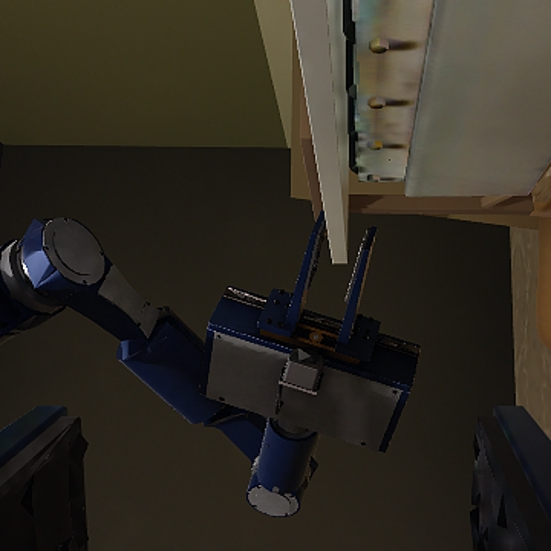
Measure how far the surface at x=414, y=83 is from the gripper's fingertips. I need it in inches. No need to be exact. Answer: 10
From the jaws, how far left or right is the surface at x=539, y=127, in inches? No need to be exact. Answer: 3 right
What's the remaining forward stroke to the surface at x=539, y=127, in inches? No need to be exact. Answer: 10
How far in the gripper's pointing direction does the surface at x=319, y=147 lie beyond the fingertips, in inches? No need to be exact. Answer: 9
